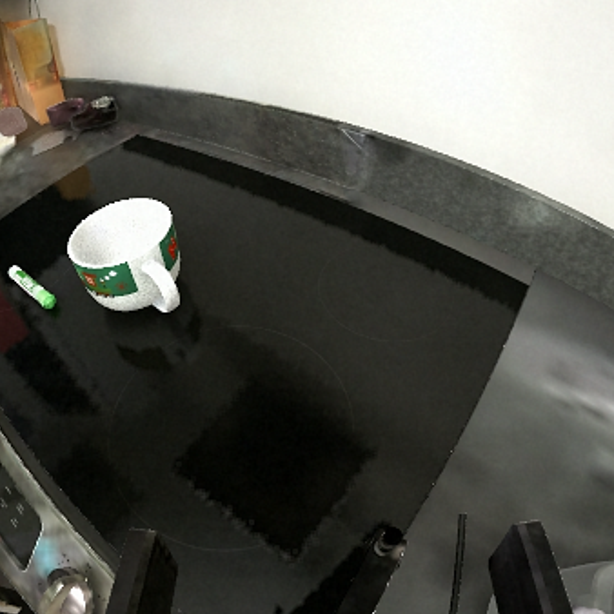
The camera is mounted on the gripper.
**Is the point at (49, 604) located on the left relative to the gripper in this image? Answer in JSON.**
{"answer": true}

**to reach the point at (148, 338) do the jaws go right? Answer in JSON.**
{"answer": false}

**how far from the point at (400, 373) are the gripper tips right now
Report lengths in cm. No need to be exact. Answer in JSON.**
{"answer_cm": 32}

